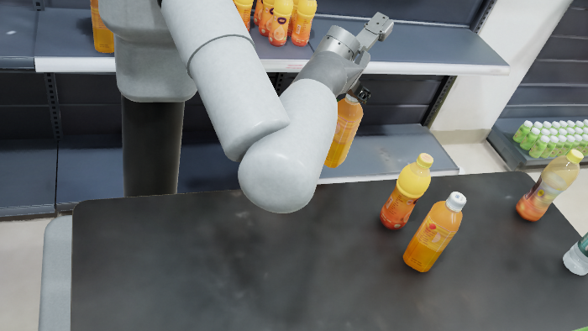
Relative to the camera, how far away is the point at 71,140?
77.17 inches

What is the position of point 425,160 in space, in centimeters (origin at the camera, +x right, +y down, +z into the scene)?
(26.9, -1.1, 97.7)

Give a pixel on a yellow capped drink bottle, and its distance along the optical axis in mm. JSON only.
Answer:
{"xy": [563, 175], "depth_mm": 1118}

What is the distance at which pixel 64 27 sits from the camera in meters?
1.525

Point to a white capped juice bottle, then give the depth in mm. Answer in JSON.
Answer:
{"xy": [443, 223], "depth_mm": 929}

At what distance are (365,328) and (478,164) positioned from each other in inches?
78.36

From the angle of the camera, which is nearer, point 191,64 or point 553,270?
point 191,64

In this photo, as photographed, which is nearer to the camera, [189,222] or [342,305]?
[342,305]

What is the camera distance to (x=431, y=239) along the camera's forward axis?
3.155ft

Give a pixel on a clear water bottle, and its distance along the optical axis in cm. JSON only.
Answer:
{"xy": [579, 258], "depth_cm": 110.7}

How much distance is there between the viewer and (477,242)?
113.8 cm

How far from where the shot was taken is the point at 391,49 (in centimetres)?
186.8

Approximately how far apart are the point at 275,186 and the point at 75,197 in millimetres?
1487

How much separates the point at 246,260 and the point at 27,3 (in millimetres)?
1220

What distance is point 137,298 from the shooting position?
33.31 inches

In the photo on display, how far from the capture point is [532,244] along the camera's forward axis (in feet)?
3.863

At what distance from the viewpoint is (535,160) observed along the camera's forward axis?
8.436ft

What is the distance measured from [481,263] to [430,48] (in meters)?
1.123

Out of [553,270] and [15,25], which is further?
[15,25]

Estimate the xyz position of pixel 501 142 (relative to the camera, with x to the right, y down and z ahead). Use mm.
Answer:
(1176, -131, 2710)

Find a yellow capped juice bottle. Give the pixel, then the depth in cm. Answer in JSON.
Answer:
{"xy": [410, 193], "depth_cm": 101.5}
